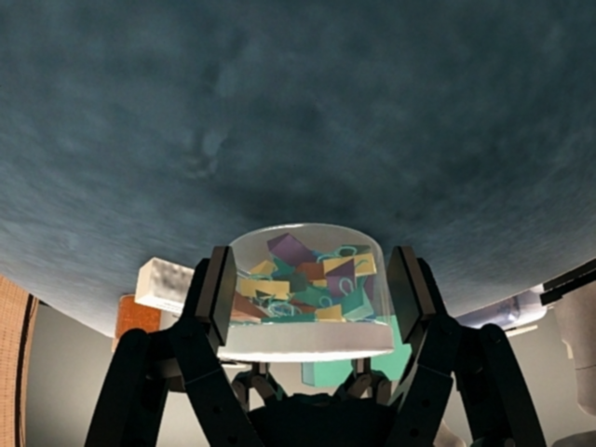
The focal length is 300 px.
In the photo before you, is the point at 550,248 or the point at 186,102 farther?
the point at 550,248

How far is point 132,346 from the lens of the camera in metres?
0.08

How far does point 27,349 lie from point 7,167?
139.3cm

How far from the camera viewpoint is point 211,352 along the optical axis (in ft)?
0.27

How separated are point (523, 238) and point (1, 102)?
31.1 cm

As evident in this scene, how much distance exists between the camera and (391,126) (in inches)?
3.70

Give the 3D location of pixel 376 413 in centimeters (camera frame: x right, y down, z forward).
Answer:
(2.2, 5.2, 6.8)

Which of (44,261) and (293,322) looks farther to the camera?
(44,261)

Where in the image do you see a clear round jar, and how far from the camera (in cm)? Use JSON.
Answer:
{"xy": [326, 282], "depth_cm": 13.3}

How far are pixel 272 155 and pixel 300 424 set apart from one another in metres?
0.09

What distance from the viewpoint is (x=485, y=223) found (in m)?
0.16

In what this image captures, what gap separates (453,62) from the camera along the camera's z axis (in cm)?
7.0

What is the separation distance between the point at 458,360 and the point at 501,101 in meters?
0.09

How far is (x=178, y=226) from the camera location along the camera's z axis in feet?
0.50

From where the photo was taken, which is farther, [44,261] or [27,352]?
[27,352]

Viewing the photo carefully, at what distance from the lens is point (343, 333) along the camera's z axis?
0.402ft

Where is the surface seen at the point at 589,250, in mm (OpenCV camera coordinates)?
(329, 30, 220)

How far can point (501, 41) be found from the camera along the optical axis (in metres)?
0.06
